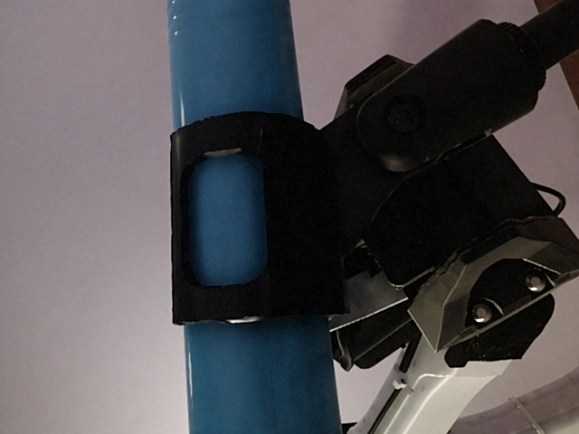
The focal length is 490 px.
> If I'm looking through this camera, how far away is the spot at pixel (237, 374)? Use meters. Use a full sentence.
The depth at the spot at pixel (237, 374) is 0.098 m.
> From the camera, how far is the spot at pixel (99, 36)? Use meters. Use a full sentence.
The z-distance from the camera to the spot at pixel (99, 36) is 0.582 m.
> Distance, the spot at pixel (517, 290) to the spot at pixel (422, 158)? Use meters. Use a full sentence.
The segment joining the spot at pixel (517, 290) and the spot at pixel (422, 158) has a length of 0.093 m.
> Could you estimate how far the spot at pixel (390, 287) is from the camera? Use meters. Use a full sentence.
From where the picture was taken, the spot at pixel (390, 287) is about 0.232 m away.
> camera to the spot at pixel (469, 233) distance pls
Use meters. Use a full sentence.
In this image, the depth of the spot at pixel (469, 233) is roughly 0.204 m.
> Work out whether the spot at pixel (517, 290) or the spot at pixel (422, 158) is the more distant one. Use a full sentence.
Between the spot at pixel (422, 158) and the spot at pixel (517, 290), the one that lies farther from the camera is the spot at pixel (517, 290).
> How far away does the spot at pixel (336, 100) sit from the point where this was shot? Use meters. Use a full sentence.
The depth at the spot at pixel (336, 100) is 0.629 m.
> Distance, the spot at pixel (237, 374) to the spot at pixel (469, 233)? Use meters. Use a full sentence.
Between the spot at pixel (237, 374) and the spot at pixel (469, 233), the distance is 0.139 m.
